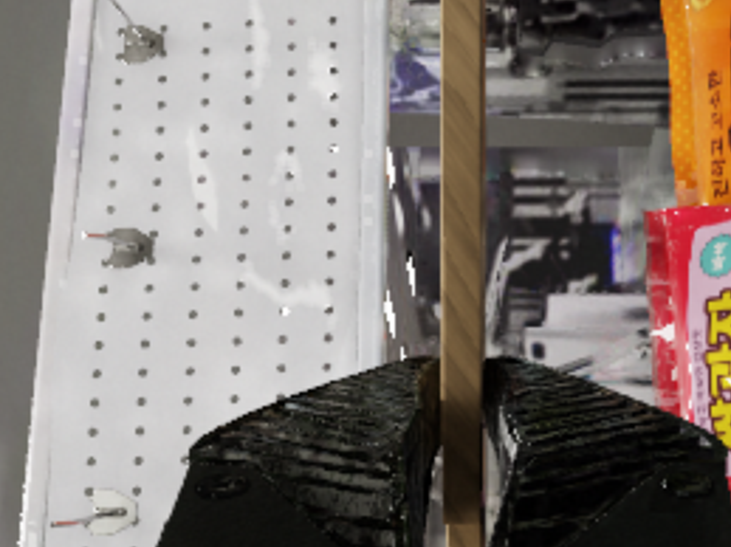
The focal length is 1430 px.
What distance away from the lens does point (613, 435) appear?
159 millimetres

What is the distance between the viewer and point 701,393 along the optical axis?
740 millimetres

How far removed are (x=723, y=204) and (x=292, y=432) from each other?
0.646 m

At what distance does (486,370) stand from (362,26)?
26.14 inches

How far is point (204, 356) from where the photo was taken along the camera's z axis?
0.794m

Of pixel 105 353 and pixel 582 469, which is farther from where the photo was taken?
pixel 105 353

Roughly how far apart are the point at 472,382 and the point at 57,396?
64.6 centimetres

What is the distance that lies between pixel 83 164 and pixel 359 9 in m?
0.184

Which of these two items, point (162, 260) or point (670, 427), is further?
point (162, 260)

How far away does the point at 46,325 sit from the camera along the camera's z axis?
0.811m

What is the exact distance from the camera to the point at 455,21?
0.568 ft

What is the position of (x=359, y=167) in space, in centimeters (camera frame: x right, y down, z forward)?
(-0.3, -6.0, 81.9)

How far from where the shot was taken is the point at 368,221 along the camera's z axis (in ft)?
2.609

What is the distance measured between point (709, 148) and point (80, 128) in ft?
1.183

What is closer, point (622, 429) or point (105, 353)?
point (622, 429)

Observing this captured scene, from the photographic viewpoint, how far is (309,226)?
2.659ft

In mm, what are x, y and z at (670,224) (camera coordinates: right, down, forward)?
(169, -27, 784)

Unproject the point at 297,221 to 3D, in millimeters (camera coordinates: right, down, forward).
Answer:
(-38, -29, 812)

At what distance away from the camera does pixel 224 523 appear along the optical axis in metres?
0.144

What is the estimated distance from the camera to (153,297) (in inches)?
31.77

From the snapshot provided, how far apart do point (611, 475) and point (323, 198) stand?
67.0cm
